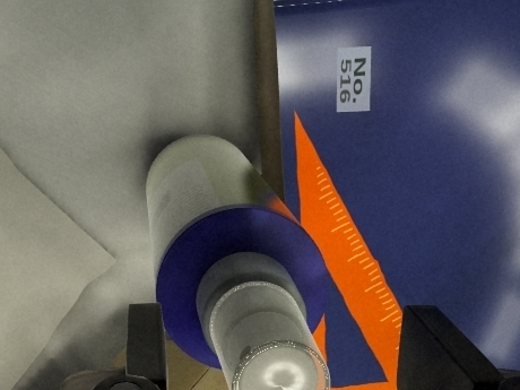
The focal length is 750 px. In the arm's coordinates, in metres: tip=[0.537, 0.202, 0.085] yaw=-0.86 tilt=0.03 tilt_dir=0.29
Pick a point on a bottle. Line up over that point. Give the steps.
Bottle: at (245, 222)
Where the gripper would land: (268, 317)
Gap right in the image ≈ -0.001 m
Gap up in the image ≈ 0.014 m
Image right, in the arm's axes = (cos(yaw), sin(yaw)) = (cos(-0.86), sin(-0.86)) = (0.652, -0.758)
Image up, in the arm's axes = (-sin(yaw), cos(yaw)) = (0.758, 0.652)
Move = gap right · image right + gap up · image up = -0.001 · (0.652, -0.758) + 0.014 · (0.758, 0.652) = (0.010, 0.010) m
New position = tip + move = (0.537, 0.202) + (0.010, 0.010) = (0.547, 0.212) m
Length of the move = √(0.010² + 0.010²) = 0.014 m
Lined up before the move (within 0.02 m)? 0.014 < 0.02, so yes
